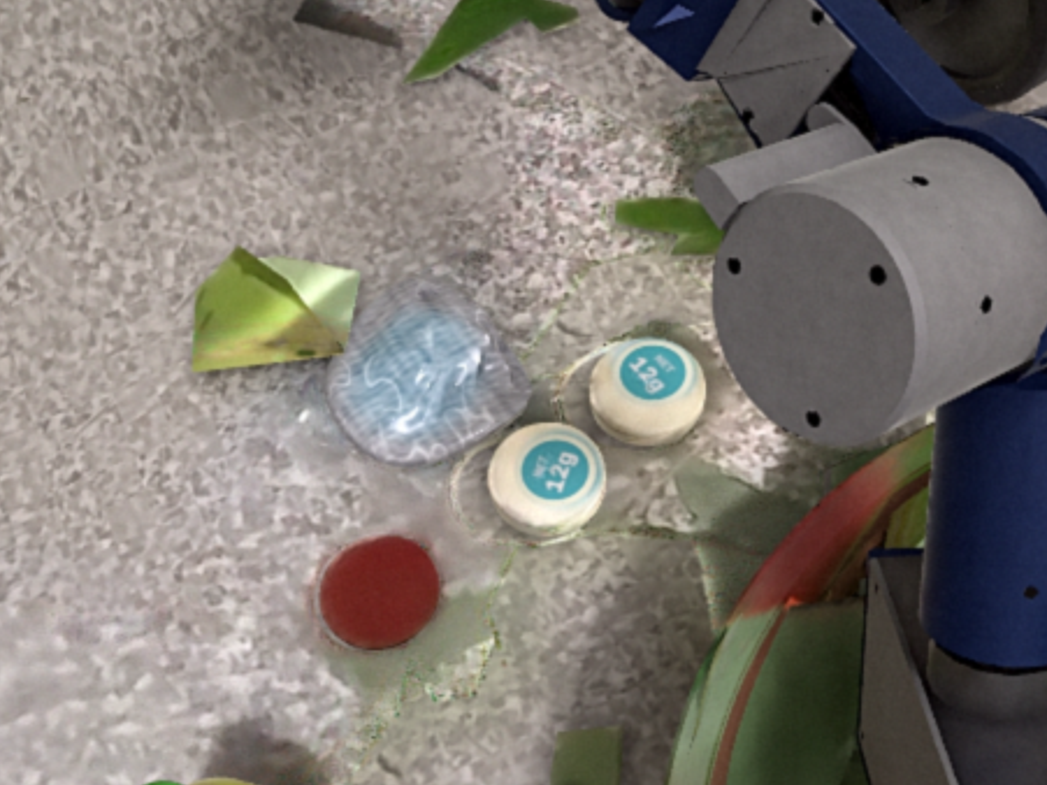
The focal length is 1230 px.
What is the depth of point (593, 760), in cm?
67.0
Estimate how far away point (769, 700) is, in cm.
47.4
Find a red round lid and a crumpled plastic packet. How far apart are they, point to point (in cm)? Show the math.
Red round lid: at (367, 586), depth ≈ 73.2 cm
Crumpled plastic packet: at (386, 393), depth ≈ 77.8 cm
Offset in the image plane ≈ 11.9 cm
Depth offset = 77.8 - 73.2 = 4.6 cm
Straight-line distance = sqrt(offset in the image plane^2 + depth offset^2) = sqrt(11.9^2 + 4.6^2) = 12.8 cm
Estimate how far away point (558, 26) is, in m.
0.915
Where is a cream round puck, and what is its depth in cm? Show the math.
Position in the image: (662, 372)
Edge pixels: (589, 391), (705, 391)
Size in pixels = 705 - 589 = 116 px
Actual size ≈ 7.0 cm
Depth = focal length * actual size / size in pixels = 1230 * 7.0 / 116 = 74.2 cm
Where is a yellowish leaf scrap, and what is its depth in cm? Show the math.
Position in the image: (286, 326)
Edge pixels: (195, 308), (352, 308)
Size in pixels = 352 - 195 = 157 px
Actual size ≈ 10.4 cm
Depth = focal length * actual size / size in pixels = 1230 * 10.4 / 157 = 81.5 cm
